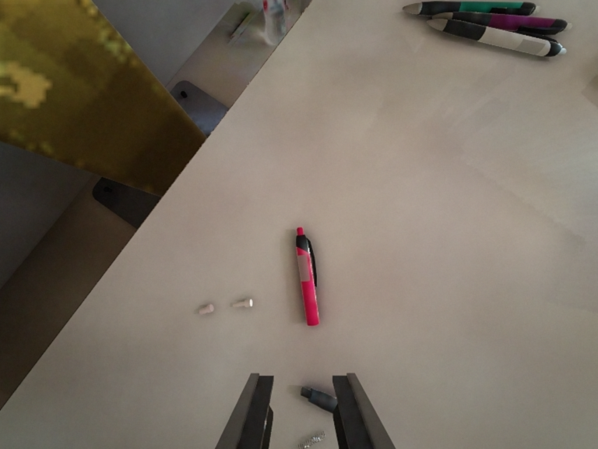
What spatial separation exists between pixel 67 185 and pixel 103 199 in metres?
0.15

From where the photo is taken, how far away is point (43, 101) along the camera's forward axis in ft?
0.64

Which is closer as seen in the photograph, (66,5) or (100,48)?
(66,5)

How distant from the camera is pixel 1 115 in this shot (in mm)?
179

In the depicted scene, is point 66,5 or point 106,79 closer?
point 66,5

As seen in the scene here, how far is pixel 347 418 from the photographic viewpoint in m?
0.08

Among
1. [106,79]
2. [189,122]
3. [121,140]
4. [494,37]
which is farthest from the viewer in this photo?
[189,122]

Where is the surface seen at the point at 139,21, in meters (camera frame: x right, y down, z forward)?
(-0.303, -0.385, 0.389)

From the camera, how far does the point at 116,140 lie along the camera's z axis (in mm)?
273

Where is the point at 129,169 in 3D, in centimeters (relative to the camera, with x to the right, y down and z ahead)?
(-26.0, -8.4, 31.4)

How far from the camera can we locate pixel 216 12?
503mm

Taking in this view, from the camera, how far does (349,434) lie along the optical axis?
7.2 cm

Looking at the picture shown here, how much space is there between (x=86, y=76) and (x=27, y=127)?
7.4cm

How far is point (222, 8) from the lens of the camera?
0.51 meters

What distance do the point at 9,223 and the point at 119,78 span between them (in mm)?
428

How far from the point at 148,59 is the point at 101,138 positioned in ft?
1.03

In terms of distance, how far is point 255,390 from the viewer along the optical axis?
0.308 ft
